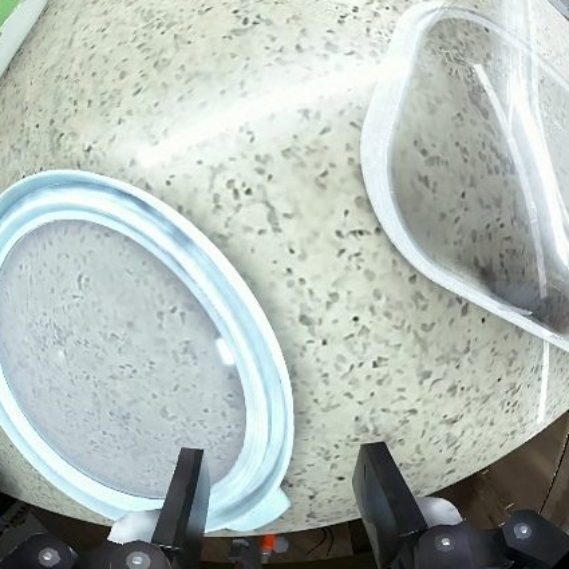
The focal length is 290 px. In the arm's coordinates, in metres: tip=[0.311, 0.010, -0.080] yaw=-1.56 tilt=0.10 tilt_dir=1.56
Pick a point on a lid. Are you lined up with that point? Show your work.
Lid: pixel (102, 321)
Spot straight below the gripper: (285, 434)
Gap right in the image ≈ -0.075 m
Gap up in the image ≈ 0.038 m
Image right, in the arm's axes = (cos(yaw), sin(yaw)) = (cos(-1.56), sin(-1.56)) = (0.011, -1.000)
Image up, in the arm's axes = (-sin(yaw), cos(yaw)) = (1.000, 0.011)
Move = gap right × image right + gap up × image up = -0.075 × (0.011, -1.000) + 0.038 × (1.000, 0.011) = (0.037, 0.075) m
New position = tip + move = (0.311, 0.010) + (0.037, 0.075) = (0.348, 0.085) m
Distance to move = √(0.037² + 0.075²) = 0.084 m
Lined up (within 0.02 m)? 0.084 ≥ 0.02, so no
